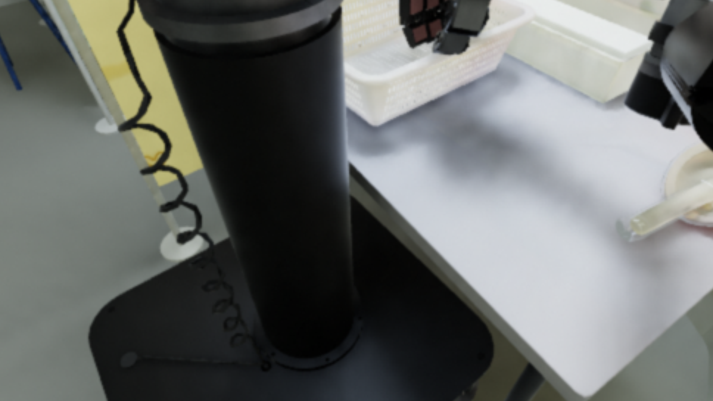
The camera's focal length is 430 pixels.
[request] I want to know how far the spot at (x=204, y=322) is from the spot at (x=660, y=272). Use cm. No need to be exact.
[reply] ~71 centimetres
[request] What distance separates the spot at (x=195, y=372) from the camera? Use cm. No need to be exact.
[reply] ~74 centimetres
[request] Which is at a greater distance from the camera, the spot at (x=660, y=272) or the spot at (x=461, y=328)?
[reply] The spot at (x=461, y=328)
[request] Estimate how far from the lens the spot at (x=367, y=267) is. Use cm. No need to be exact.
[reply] ~88 centimetres
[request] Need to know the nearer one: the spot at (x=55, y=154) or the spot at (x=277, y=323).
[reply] The spot at (x=277, y=323)
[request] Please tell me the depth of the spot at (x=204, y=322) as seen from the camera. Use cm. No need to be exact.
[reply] ~80 centimetres
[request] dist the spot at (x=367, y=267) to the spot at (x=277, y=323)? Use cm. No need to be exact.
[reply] ~27 centimetres
